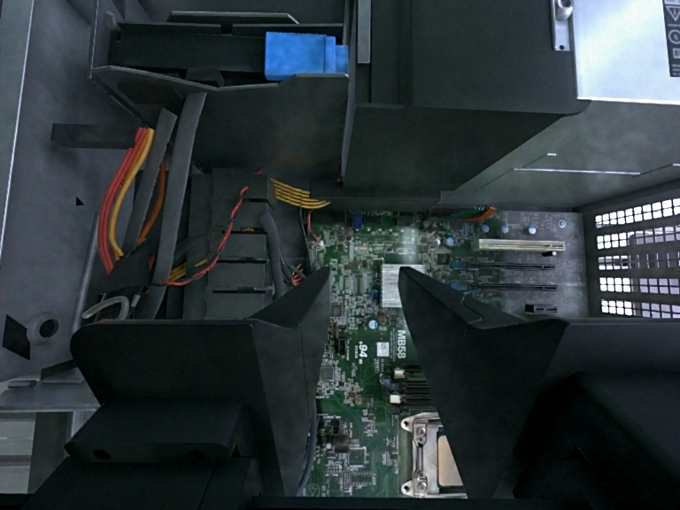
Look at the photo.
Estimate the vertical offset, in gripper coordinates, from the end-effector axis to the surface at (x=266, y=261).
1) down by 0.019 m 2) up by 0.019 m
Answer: 1) down by 0.019 m
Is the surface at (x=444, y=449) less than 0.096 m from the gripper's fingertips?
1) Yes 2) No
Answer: 2) No
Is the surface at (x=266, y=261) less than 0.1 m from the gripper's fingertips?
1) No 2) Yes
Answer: 2) Yes
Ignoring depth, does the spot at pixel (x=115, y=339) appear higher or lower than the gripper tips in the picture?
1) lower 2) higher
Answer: 1) lower
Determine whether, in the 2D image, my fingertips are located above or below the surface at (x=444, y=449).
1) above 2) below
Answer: 1) above
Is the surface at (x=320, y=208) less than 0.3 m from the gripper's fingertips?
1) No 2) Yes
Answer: 2) Yes
